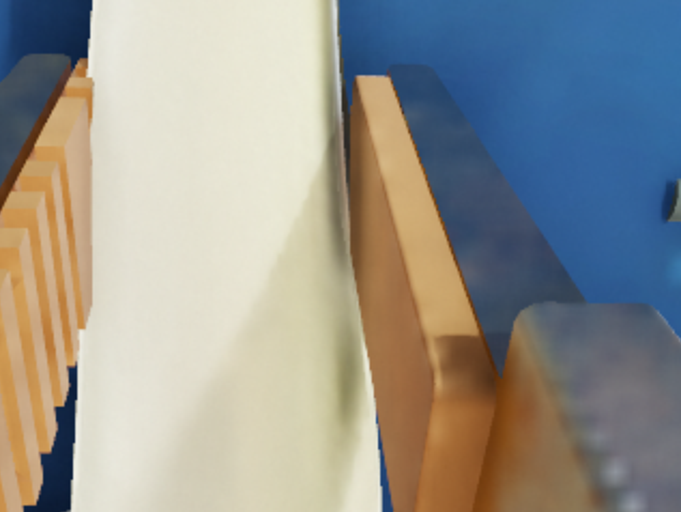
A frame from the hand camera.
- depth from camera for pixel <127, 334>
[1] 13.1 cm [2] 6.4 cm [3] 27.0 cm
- 2
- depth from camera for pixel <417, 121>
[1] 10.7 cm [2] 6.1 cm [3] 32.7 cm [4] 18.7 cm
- 2
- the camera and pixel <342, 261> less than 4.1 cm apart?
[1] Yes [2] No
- 2
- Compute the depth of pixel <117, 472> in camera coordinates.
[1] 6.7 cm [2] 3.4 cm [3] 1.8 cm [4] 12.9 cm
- 1
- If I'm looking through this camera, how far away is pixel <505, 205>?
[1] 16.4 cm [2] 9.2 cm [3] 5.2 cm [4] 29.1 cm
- 3
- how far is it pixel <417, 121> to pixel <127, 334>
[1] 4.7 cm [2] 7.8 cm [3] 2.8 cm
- 3
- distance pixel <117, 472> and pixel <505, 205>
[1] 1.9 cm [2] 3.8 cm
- 2
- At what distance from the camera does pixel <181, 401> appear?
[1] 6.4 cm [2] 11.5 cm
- 1
